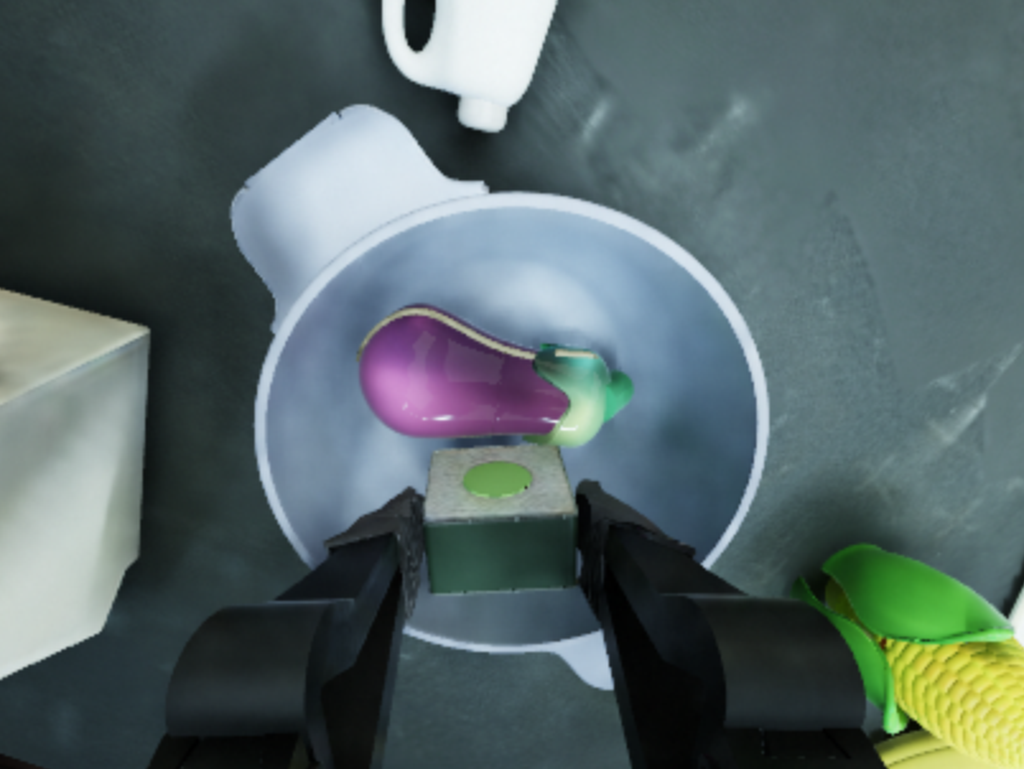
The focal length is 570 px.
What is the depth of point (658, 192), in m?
0.16
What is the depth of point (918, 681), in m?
0.17
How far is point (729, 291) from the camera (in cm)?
17.5
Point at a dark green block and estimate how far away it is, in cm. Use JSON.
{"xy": [533, 538], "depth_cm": 13.4}
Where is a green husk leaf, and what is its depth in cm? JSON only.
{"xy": [874, 586], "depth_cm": 18.5}
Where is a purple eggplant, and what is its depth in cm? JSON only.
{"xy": [459, 385], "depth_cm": 14.7}
